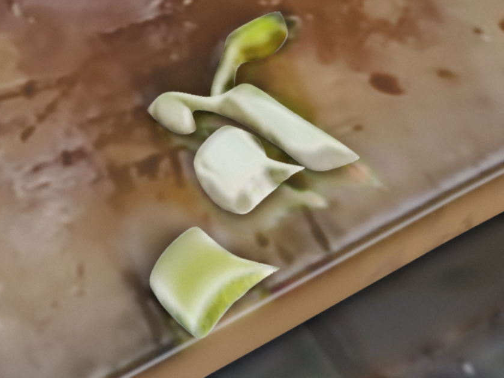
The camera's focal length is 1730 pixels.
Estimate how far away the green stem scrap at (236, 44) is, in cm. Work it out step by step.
Real size ≈ 1.1 cm
Opposite edges: (228, 35), (251, 61)
Size in pixels = √((251 - 228)² + (61 - 35)²) = 35 px
Depth = focal length × real size / size in pixels = 1730 × 1.1 / 35 = 54.4 cm
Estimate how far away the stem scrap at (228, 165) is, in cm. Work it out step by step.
Real size ≈ 2.5 cm
Opposite edges: (199, 147), (270, 192)
Size in pixels = √((270 - 199)² + (192 - 147)²) = 84 px
Depth = focal length × real size / size in pixels = 1730 × 2.5 / 84 = 51.5 cm
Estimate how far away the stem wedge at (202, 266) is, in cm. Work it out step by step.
Real size ≈ 2.5 cm
Opposite edges: (176, 238), (234, 301)
Size in pixels = √((234 - 176)² + (301 - 238)²) = 86 px
Depth = focal length × real size / size in pixels = 1730 × 2.5 / 86 = 50.3 cm
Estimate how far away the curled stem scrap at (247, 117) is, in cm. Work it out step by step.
Real size ≈ 5.7 cm
Opposite edges: (161, 94), (342, 143)
Size in pixels = √((342 - 161)² + (143 - 94)²) = 188 px
Depth = focal length × real size / size in pixels = 1730 × 5.7 / 188 = 52.5 cm
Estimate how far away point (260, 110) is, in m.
0.510
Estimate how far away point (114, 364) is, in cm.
46.7
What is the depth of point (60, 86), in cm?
52.8
